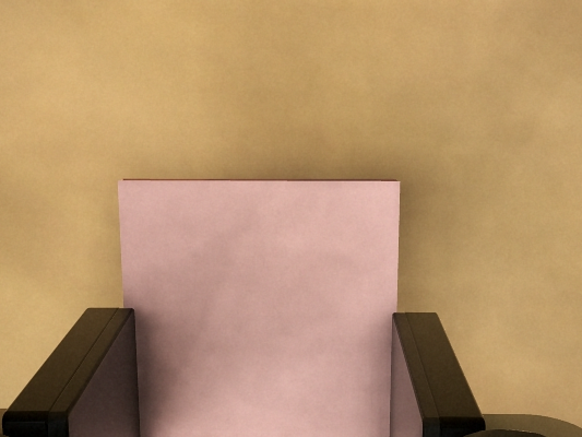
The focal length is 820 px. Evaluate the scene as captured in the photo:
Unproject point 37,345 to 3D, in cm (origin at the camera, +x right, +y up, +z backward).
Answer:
(-4.8, -2.4, -15.7)

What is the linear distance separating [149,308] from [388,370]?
0.04 meters

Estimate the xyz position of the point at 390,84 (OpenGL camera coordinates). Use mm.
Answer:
(17, 23, -144)

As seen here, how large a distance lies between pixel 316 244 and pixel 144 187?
0.02 meters

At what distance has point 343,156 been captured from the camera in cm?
14.7

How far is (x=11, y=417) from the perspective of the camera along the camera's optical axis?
82 millimetres

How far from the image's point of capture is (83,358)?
0.10m

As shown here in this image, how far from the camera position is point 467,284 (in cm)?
15.2

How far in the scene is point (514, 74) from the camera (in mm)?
142

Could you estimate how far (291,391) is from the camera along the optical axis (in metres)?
0.12

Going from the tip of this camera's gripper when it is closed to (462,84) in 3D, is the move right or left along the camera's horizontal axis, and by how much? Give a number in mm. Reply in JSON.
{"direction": "right", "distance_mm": 34}

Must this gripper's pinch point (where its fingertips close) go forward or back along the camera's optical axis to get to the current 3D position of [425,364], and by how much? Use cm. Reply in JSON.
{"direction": "back", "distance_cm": 2.5}

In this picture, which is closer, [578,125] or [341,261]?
[341,261]

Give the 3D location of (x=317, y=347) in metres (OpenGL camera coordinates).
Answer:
(0.004, -0.018, -0.116)

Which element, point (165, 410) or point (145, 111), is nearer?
point (165, 410)

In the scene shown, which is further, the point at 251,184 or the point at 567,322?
the point at 567,322

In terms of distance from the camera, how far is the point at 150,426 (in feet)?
0.39

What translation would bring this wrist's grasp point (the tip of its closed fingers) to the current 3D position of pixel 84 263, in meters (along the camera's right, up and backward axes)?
(-0.034, 0.014, -0.033)

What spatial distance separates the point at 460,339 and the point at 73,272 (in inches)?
2.88

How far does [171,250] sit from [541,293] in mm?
74

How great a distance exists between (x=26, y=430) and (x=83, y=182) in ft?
0.24

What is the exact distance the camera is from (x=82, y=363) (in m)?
0.10

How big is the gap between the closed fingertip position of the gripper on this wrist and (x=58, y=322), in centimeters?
5.3

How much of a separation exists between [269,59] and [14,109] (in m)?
0.05

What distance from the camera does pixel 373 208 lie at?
111mm
